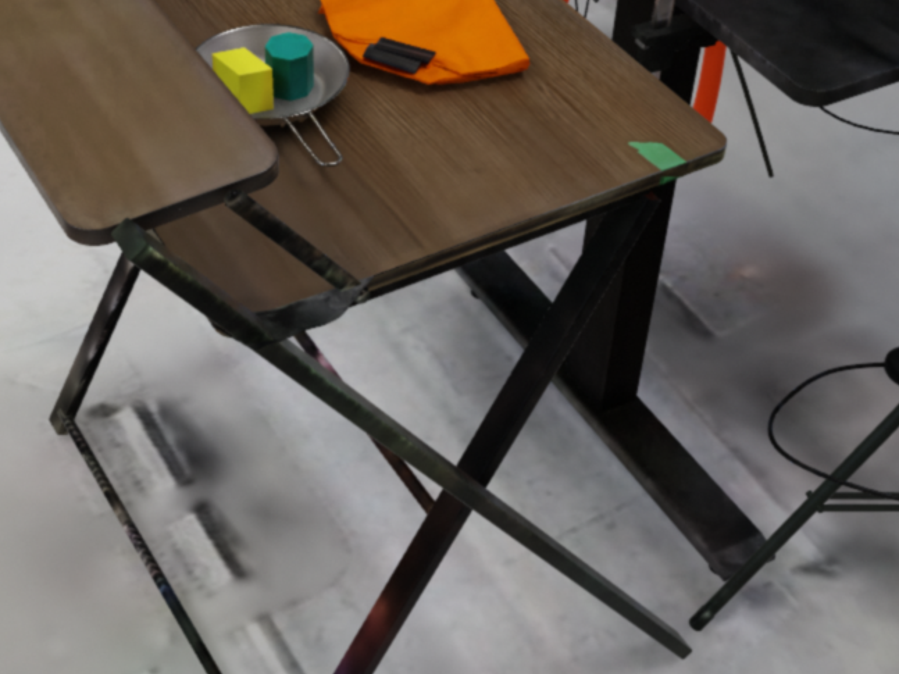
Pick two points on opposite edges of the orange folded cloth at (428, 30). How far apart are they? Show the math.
Real size ~ 14.4 cm
Edges: (343, 45), (505, 18)
Size in the image = sqrt((505 - 343)**2 + (45 - 18)**2) = 164 px
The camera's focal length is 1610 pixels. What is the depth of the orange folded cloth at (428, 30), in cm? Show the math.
Depth = focal length * real size / size in the image = 1610 * 14.4 / 164 = 141.4 cm
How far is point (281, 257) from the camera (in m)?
1.188
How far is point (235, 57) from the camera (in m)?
1.305
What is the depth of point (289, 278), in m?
1.171
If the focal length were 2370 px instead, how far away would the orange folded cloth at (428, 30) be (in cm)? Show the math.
Depth = focal length * real size / size in the image = 2370 * 14.4 / 164 = 208.1 cm
